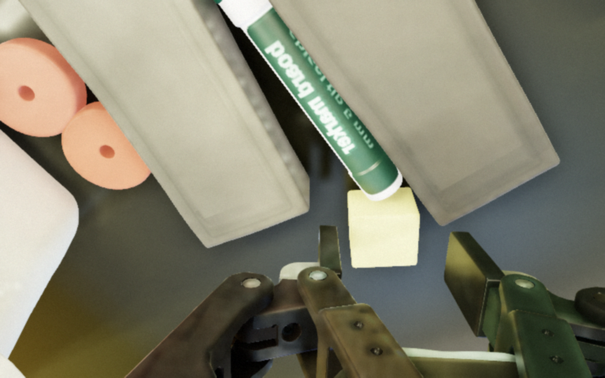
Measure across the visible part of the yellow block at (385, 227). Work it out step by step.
Actual size ≈ 2.8 cm
Edges: (349, 229), (419, 226)
Size in pixels = √((419 − 349)² + (229 − 226)²) = 70 px
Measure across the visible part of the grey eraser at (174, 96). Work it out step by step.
Actual size ≈ 5.1 cm
Edges: (124, 135), (239, 48)
Size in pixels = √((239 − 124)² + (135 − 48)²) = 144 px
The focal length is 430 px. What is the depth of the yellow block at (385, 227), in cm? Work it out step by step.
Distance from the camera = focal length × actual size ÷ size in pixels = 430 × 2.8 ÷ 70 = 17.2 cm
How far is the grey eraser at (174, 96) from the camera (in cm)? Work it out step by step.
Distance from the camera = focal length × actual size ÷ size in pixels = 430 × 5.1 ÷ 144 = 15.2 cm
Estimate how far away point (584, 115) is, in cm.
17.2
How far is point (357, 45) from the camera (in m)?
0.14
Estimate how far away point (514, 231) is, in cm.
20.3
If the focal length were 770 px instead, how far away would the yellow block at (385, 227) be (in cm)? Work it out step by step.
Distance from the camera = focal length × actual size ÷ size in pixels = 770 × 2.8 ÷ 70 = 30.8 cm
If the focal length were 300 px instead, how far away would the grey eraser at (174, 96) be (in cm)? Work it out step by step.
Distance from the camera = focal length × actual size ÷ size in pixels = 300 × 5.1 ÷ 144 = 10.6 cm
